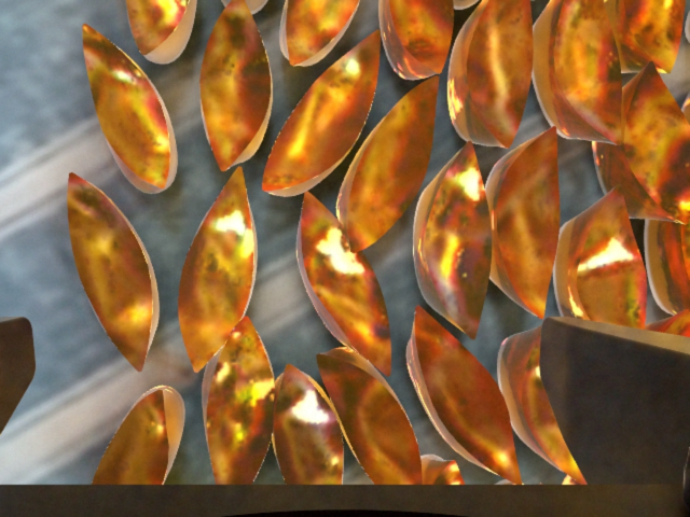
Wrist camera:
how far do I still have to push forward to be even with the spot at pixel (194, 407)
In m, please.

Approx. 0.110 metres.

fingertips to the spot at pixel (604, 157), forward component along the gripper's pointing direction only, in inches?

Approx. 5.2 inches.

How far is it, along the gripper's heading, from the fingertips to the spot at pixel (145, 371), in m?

Approx. 0.111 metres.

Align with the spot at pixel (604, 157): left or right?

Right.

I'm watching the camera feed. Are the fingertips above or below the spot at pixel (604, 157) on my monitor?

Below.

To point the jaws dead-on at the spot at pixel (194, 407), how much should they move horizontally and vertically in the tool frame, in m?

Left by 0.042 metres, down by 0.059 metres.

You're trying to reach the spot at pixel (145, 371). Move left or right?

Left.

